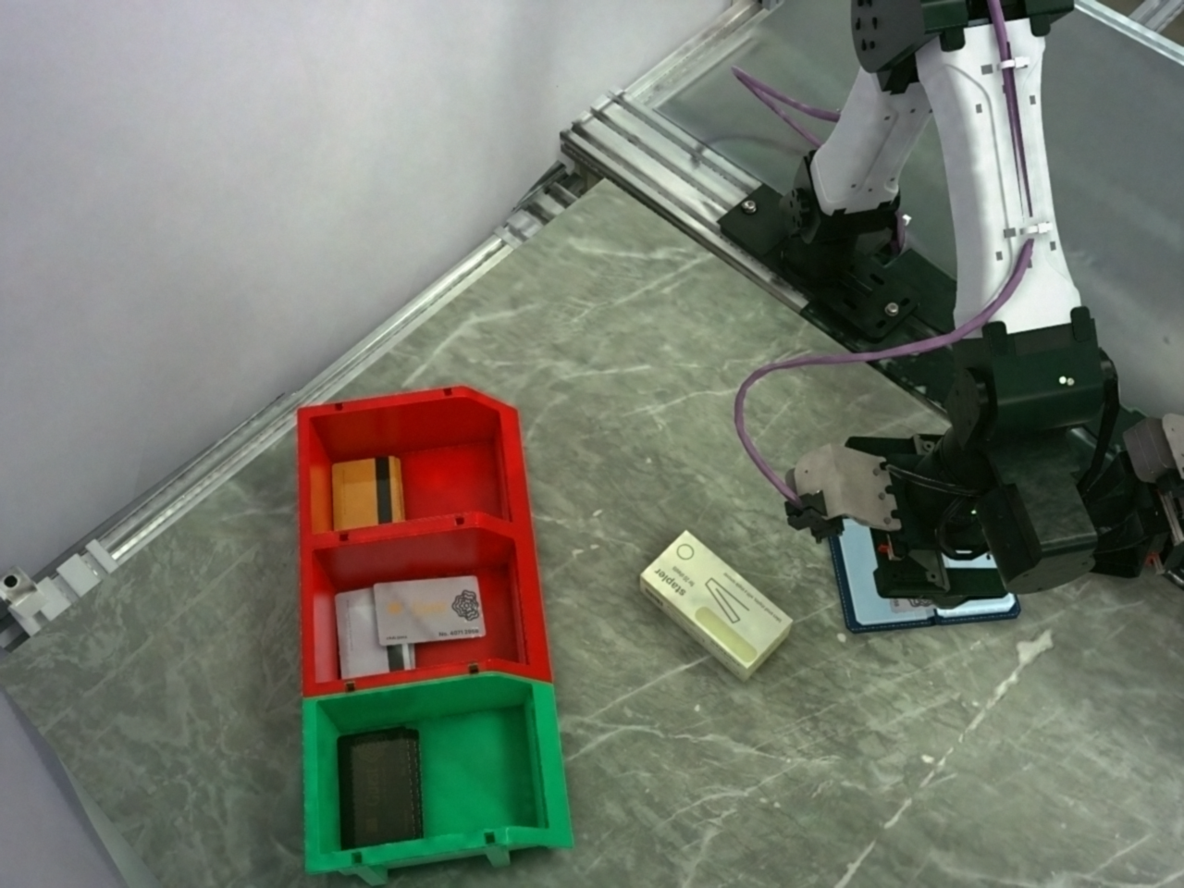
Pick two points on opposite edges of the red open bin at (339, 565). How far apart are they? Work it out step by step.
True size: about 18.6 cm
Opposite edges: (300, 615), (541, 602)
Apparent size = sqrt((541 - 300)^2 + (615 - 602)^2) = 241 px
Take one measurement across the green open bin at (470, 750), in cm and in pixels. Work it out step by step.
True size: about 18.6 cm
Opposite edges: (304, 796), (562, 760)
Apparent size = sqrt((562 - 304)^2 + (796 - 760)^2) = 260 px
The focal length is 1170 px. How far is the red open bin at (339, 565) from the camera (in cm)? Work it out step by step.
Distance = focal length * true size / apparent size = 1170 * 18.6 / 241 = 90.3 cm
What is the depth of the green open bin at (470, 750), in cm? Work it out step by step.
Distance = focal length * true size / apparent size = 1170 * 18.6 / 260 = 83.7 cm
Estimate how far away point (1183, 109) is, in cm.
120.7
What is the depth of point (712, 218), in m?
1.16
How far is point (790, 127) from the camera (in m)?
1.21
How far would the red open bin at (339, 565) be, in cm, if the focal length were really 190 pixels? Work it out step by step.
Distance = focal length * true size / apparent size = 190 * 18.6 / 241 = 14.7 cm
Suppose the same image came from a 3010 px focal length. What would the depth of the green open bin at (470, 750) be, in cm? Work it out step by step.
Distance = focal length * true size / apparent size = 3010 * 18.6 / 260 = 215.3 cm
